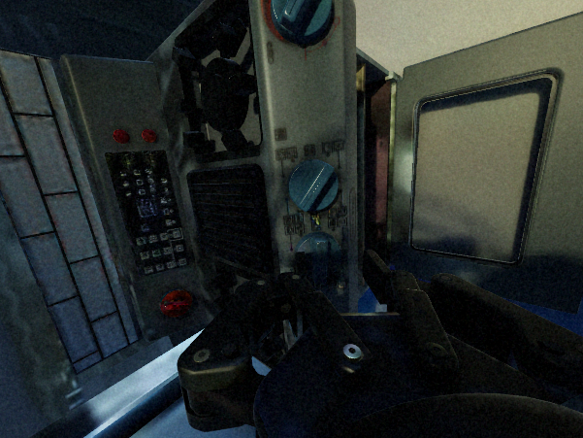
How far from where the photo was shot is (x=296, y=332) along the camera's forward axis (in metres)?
0.11

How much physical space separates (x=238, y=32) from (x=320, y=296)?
0.641 feet

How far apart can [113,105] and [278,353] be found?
0.33 m

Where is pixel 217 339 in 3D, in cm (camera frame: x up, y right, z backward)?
(-4.3, -2.7, -7.9)

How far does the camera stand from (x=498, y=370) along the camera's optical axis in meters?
0.07

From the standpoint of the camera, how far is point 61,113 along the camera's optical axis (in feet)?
0.79

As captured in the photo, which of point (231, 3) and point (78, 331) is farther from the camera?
point (78, 331)

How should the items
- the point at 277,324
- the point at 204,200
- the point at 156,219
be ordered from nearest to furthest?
the point at 277,324
the point at 204,200
the point at 156,219

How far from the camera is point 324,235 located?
0.616ft

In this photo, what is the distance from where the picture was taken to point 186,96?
0.23 metres

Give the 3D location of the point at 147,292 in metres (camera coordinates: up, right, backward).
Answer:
(-0.100, -0.194, -0.297)

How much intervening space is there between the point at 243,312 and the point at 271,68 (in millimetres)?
164

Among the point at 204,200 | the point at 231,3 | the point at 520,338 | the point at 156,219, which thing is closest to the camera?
the point at 520,338

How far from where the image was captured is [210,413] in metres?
0.07

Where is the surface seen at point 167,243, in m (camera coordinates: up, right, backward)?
(-0.033, -0.167, -0.298)

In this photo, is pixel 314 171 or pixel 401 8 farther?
pixel 401 8

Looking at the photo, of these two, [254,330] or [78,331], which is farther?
[78,331]

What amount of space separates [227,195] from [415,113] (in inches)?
13.61

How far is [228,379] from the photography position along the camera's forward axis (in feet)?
0.23

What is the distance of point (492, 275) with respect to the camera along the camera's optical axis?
36.0cm

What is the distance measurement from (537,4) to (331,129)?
0.39 meters

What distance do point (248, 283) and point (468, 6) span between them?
0.51m

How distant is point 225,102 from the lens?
0.21 meters
